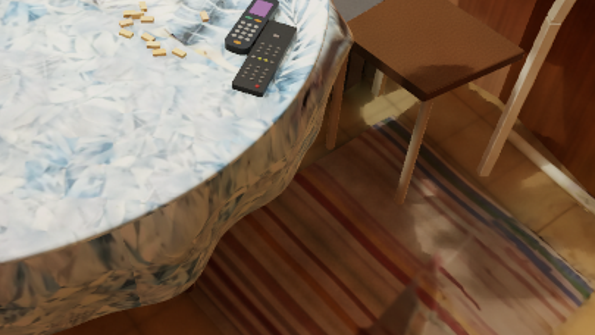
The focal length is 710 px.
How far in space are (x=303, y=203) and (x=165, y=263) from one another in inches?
35.54

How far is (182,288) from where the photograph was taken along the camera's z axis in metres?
1.030

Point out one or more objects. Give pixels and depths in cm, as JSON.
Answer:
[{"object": "large black remote", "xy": [275, 38], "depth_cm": 111.8}]

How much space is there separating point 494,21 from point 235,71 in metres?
1.164

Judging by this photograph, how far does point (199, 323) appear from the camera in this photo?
63.80 inches

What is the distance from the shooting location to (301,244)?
69.53 inches

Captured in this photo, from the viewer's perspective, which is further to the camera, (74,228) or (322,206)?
(322,206)

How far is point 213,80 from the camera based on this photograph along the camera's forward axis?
1.067 m

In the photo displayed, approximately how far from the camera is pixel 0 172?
93.5 centimetres

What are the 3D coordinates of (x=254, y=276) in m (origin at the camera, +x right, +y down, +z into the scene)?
(-0.100, 0.262, 1.699)

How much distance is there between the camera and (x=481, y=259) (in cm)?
176.9

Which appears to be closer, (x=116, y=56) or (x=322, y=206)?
(x=116, y=56)

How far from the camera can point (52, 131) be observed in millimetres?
984

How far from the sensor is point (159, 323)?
161.6 centimetres

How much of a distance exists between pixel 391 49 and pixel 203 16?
1.935ft

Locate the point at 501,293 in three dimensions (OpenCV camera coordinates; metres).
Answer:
(0.504, 0.310, 1.708)

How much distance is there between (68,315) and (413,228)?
3.411 feet

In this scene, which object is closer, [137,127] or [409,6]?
[137,127]
